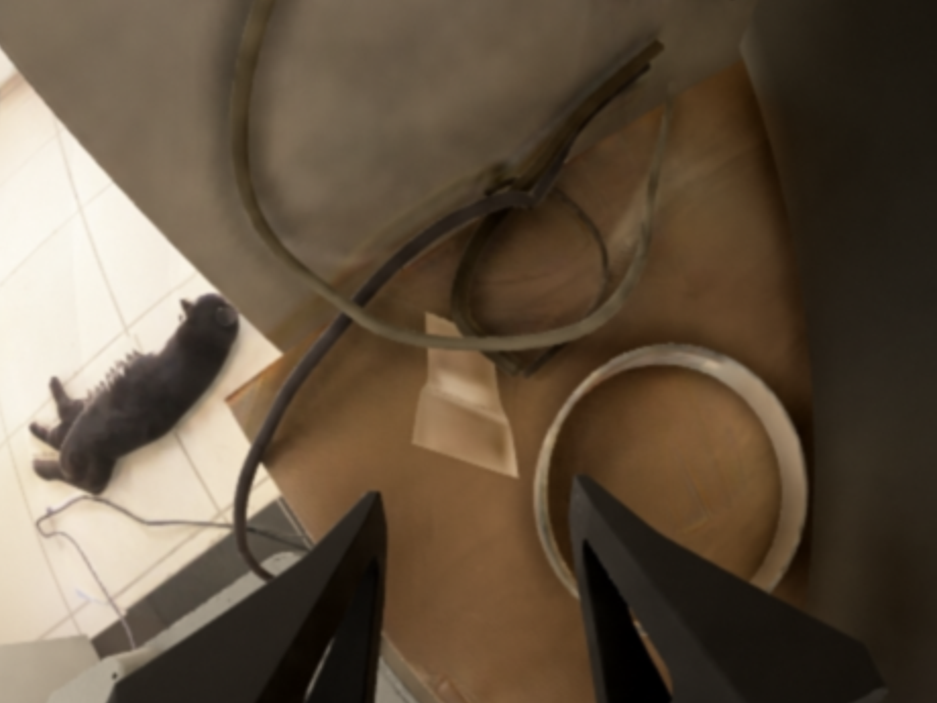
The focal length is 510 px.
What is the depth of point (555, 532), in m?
0.138
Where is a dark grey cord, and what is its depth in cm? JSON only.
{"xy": [402, 261], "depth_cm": 14.6}
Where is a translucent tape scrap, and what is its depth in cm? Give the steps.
Location: (463, 430)
Opposite edges: (464, 460), (484, 356)
Size in the image = √((484 - 464)² + (460 - 356)²) = 106 px
Physical size ≈ 3.1 cm
Depth = focal length · physical size / size in the image = 510 · 3.1 / 106 = 14.9 cm
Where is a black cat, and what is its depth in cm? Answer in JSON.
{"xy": [157, 402], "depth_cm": 84.2}
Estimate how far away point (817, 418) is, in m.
0.126
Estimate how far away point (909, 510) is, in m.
0.079
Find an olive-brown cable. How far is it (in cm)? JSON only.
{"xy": [546, 153], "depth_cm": 16.7}
